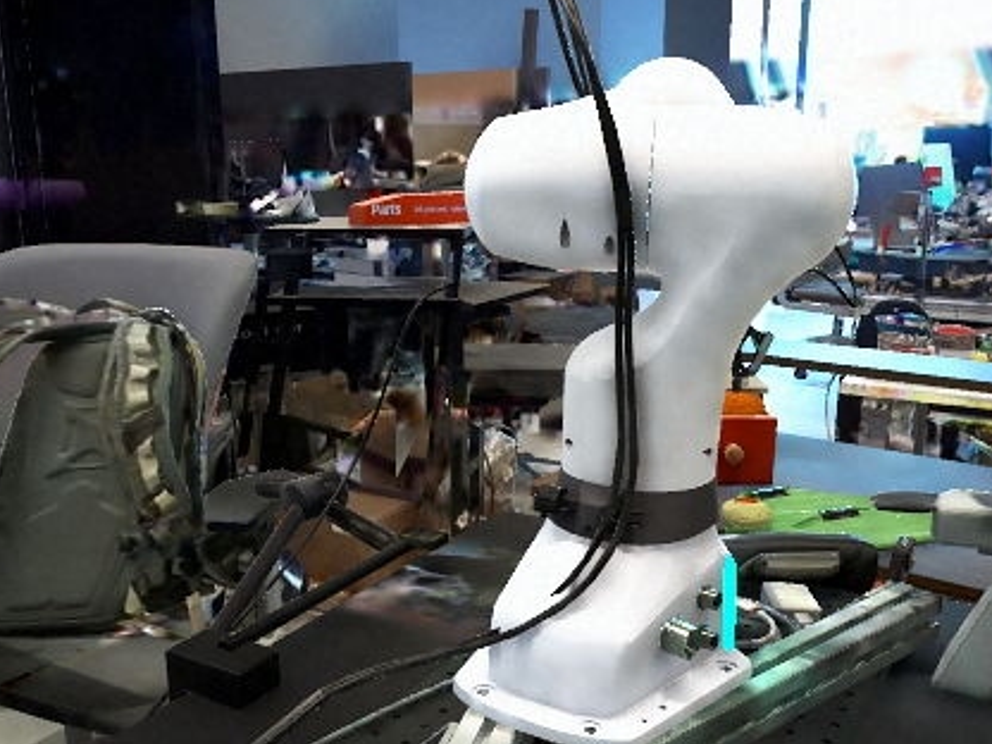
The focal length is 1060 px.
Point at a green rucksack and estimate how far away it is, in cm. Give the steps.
Location: (96, 411)
Edge pixels: (66, 324), (80, 627)
Size in the image = √((80 - 66)² + (627 - 324)²) = 303 px
Actual size ≈ 45.3 cm
Depth = focal length · actual size / size in the image = 1060 · 45.3 / 303 = 158.5 cm
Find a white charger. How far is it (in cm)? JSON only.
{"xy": [780, 592], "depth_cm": 93.6}
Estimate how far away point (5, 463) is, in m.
1.570
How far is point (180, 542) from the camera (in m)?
1.612
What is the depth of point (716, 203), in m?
0.654
